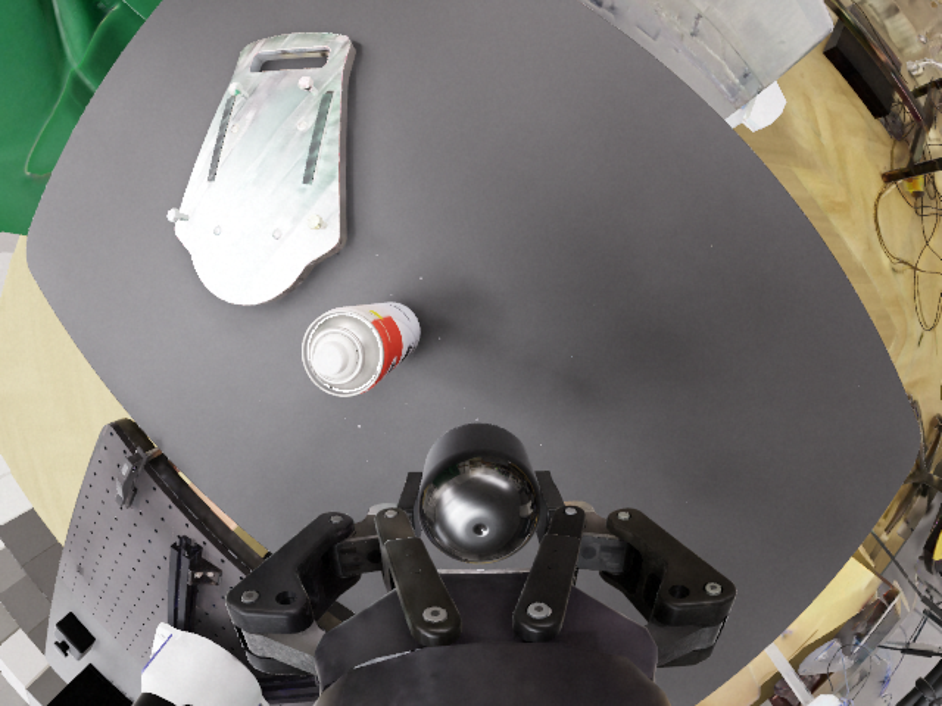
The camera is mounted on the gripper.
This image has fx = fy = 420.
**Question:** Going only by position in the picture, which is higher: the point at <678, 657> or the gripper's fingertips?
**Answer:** The gripper's fingertips are higher in the picture.

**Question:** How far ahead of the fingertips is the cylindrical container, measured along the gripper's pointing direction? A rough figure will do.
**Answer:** Still 5 centimetres.

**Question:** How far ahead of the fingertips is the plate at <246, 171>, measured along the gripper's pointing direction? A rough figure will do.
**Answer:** Still 18 centimetres.

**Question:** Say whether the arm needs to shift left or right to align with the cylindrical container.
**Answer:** Left, judging by the image.

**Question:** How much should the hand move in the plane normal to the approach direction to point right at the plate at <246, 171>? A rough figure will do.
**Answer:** You'd move 22 centimetres left and 21 centimetres up.

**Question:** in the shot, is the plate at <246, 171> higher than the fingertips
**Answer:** Yes.

